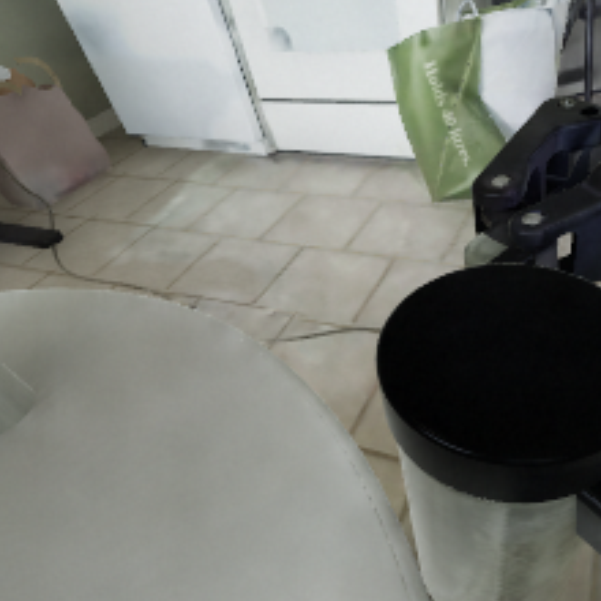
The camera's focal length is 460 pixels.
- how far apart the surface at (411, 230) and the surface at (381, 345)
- ~1.37 m
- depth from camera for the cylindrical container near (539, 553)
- ~0.07 m
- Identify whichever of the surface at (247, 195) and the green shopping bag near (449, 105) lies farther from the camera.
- The surface at (247, 195)
